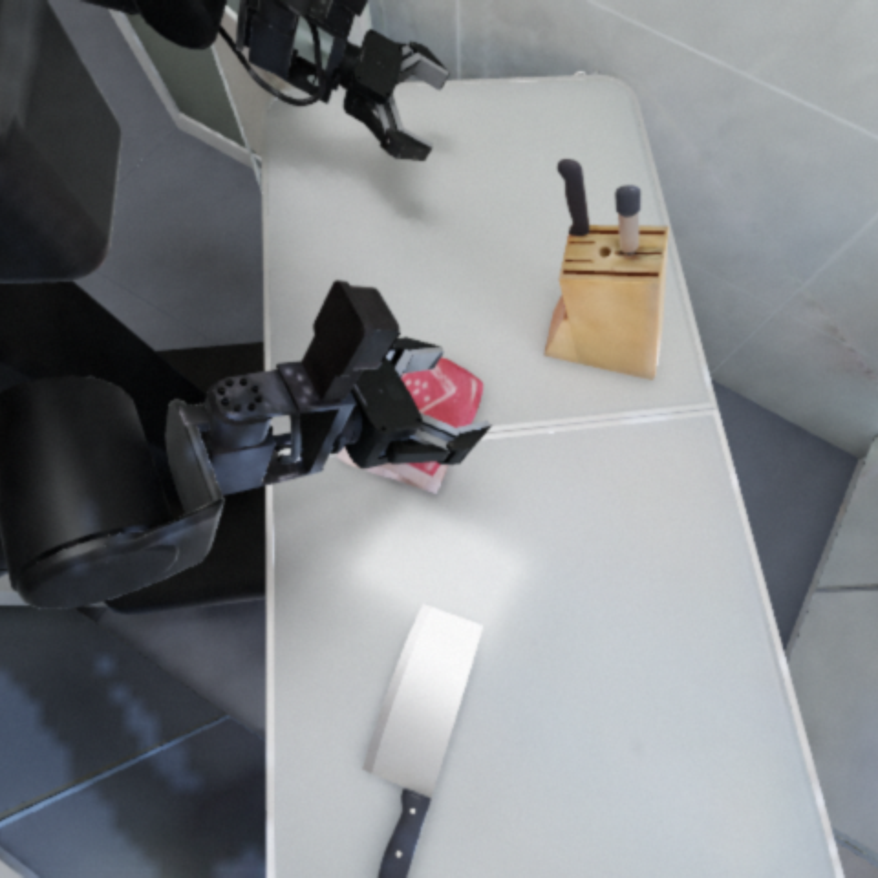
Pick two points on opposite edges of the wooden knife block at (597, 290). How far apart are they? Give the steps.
Actual size ≈ 11.3 cm
Edge pixels: (559, 283), (663, 303)
Apparent size = √((663 − 559)² + (303 − 283)²) = 106 px
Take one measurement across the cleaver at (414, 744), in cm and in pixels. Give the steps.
Actual size ≈ 8.1 cm
Edge pixels: (373, 732), (444, 753)
Apparent size = √((444 − 373)² + (753 − 732)²) = 74 px
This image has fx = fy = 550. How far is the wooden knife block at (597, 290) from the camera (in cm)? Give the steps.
Distance = focal length × actual size / apparent size = 550 × 11.3 / 106 = 58.6 cm
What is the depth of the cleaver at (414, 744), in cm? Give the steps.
Distance = focal length × actual size / apparent size = 550 × 8.1 / 74 = 60.2 cm
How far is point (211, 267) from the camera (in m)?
1.55
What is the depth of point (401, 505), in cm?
68.7
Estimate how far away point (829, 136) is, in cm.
85.1
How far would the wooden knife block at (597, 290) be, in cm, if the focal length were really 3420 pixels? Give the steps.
Distance = focal length × actual size / apparent size = 3420 × 11.3 / 106 = 364.6 cm
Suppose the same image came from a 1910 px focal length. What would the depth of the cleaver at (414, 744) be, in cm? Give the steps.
Distance = focal length × actual size / apparent size = 1910 × 8.1 / 74 = 209.1 cm
